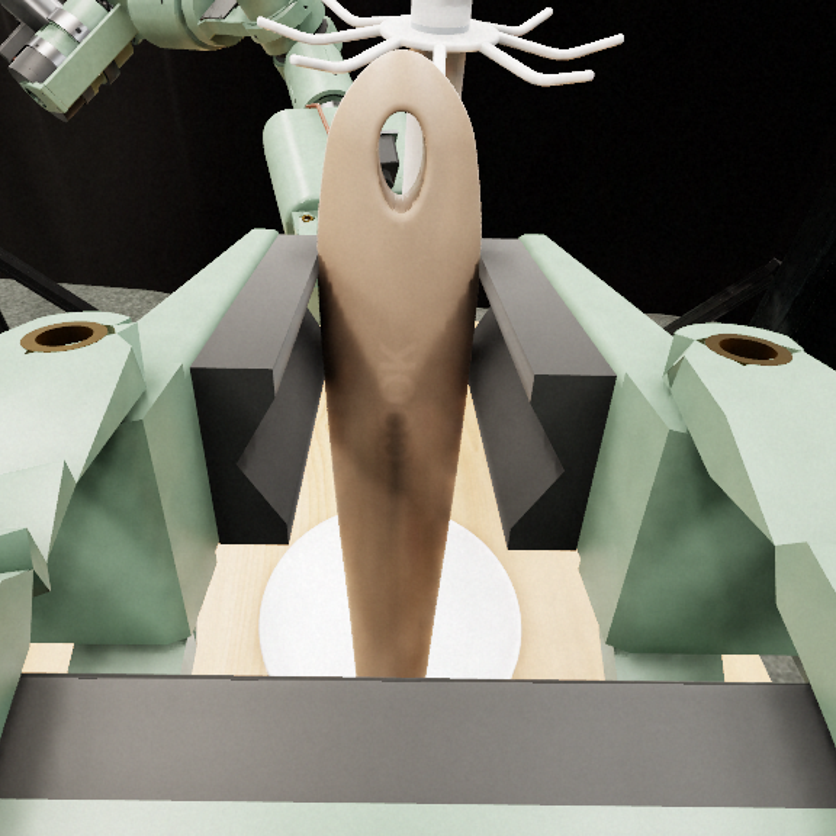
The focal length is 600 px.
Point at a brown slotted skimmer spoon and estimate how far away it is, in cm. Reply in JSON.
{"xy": [375, 341], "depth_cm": 8.7}
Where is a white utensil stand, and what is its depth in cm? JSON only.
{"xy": [427, 26], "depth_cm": 18.7}
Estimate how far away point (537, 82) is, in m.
0.176
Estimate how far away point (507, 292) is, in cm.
7.4
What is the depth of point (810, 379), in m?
0.041
